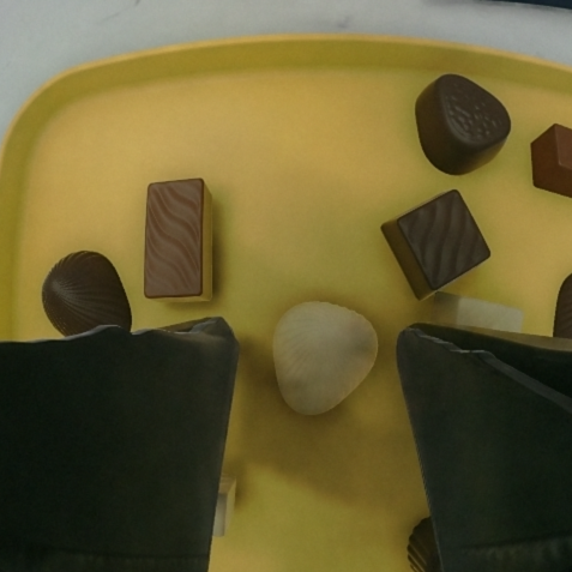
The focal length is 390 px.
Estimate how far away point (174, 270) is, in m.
0.10
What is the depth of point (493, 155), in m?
0.12
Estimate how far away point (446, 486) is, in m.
0.07
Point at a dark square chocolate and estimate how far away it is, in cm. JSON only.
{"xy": [444, 241], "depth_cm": 10.7}
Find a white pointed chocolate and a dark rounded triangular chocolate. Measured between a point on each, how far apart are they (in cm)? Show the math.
White pointed chocolate: pixel (347, 341), depth ≈ 10.4 cm
Dark rounded triangular chocolate: pixel (470, 116), depth ≈ 10.6 cm
Difference across the image ≈ 8.0 cm
Depth difference = 10.6 − 10.4 = 0.2 cm
Distance = √(difference across the image² + depth difference²) = √(8.0² + 0.2²) = 8.0 cm
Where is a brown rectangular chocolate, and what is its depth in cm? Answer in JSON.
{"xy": [559, 163], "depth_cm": 10.6}
